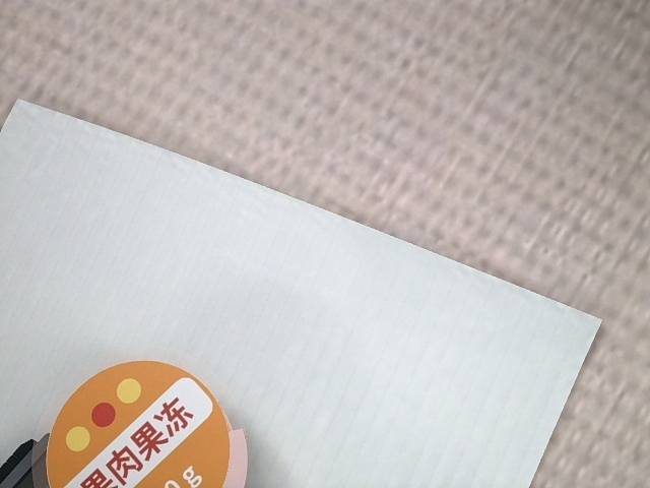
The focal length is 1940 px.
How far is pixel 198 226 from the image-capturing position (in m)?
0.85

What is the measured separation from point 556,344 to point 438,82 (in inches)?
5.08

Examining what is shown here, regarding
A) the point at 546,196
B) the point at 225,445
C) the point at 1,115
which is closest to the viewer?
the point at 225,445

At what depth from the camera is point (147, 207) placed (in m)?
0.85

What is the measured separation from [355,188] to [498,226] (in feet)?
0.21

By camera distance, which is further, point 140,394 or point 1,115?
point 1,115

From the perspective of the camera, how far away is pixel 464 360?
0.81 metres

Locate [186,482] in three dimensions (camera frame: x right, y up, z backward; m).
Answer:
(-0.055, -0.094, -0.767)

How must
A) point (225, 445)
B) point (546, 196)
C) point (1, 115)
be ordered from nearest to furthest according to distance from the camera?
point (225, 445)
point (546, 196)
point (1, 115)

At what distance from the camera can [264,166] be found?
853 mm

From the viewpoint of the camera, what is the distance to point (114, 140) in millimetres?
866

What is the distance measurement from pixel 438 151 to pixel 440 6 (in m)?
0.07

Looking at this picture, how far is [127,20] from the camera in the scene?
886mm

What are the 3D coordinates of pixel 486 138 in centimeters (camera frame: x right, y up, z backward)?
(7.0, 4.5, -83.5)

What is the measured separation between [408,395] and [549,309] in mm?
69

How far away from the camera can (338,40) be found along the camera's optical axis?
862mm

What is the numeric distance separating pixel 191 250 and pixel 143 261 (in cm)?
2.2

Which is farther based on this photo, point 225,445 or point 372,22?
point 372,22

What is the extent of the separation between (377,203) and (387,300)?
4.4 cm

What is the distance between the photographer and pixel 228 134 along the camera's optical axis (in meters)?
0.86

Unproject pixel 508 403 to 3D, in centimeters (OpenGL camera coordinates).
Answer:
(7.5, -6.5, -79.8)

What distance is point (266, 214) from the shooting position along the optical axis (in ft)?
2.76
